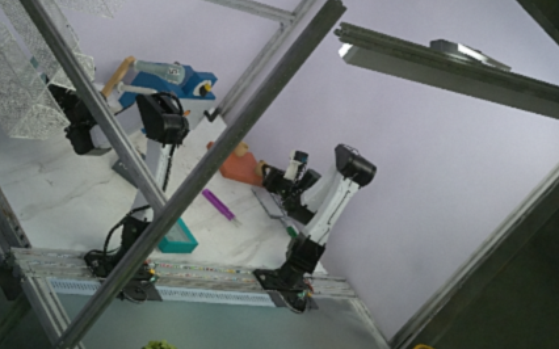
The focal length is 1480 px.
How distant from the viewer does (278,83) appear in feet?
9.626

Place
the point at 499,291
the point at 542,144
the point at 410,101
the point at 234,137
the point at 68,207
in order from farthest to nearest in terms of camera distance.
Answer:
the point at 499,291, the point at 410,101, the point at 542,144, the point at 68,207, the point at 234,137

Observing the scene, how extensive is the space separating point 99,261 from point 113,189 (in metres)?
0.369

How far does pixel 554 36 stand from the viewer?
4081 millimetres

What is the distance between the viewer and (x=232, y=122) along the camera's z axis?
2995mm

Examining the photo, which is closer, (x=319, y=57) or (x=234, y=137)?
(x=234, y=137)

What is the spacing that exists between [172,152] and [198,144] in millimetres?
854

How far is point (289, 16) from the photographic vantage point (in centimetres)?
449.0

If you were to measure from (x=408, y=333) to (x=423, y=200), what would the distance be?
37.6 cm

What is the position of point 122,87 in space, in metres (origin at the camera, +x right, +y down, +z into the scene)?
(-0.423, -0.235, 3.996)

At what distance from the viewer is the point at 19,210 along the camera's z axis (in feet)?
11.621

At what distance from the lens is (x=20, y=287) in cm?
345.9

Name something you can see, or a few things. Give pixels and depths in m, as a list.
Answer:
- draining rack (114,83): 3.996 m
- flask (175,76): 3.917 m

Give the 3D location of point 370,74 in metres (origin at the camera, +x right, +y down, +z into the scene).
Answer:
(0.267, -0.294, 4.330)

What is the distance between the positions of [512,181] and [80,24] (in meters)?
1.264

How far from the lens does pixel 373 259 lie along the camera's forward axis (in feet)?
14.022

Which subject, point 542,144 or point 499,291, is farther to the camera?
point 499,291

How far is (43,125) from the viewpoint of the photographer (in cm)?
361.7
